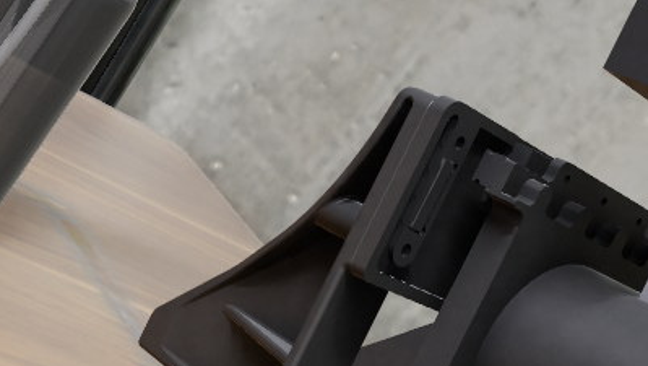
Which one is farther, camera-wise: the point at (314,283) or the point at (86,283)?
point at (86,283)

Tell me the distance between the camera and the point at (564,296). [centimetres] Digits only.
39.7

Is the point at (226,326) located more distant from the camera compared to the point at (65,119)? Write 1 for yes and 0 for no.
0

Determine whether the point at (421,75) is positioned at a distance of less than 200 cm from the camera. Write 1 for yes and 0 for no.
1

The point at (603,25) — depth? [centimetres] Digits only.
91.5

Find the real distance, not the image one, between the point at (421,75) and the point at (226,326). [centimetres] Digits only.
58.4

